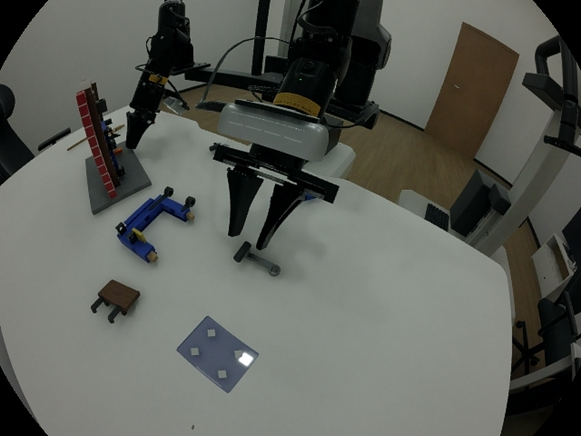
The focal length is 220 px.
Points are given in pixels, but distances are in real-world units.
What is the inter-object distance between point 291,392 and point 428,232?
32.8cm

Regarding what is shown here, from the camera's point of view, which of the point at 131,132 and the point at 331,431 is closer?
the point at 331,431

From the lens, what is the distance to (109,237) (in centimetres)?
24.5

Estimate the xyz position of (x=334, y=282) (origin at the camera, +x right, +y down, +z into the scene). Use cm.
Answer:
(5.2, 7.6, 25.6)

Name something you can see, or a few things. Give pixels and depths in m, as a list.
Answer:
- pane (228, 370): 0.168 m
- dark grey crank handle (270, 265): 0.254 m

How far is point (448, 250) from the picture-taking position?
0.318 metres

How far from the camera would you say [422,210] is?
0.935 m

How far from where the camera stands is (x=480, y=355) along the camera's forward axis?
0.187 m

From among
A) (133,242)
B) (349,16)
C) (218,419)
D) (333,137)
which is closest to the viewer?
(218,419)

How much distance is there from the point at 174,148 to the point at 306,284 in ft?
1.249

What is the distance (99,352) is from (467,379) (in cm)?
42.9

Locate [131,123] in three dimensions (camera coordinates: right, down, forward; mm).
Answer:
(-307, -181, 330)

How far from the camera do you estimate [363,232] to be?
0.320 metres

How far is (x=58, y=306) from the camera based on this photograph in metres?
0.157

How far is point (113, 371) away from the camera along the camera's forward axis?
5.41 inches

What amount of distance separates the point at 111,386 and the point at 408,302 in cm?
35.4

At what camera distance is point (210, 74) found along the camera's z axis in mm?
627

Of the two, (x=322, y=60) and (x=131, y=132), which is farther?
(x=131, y=132)
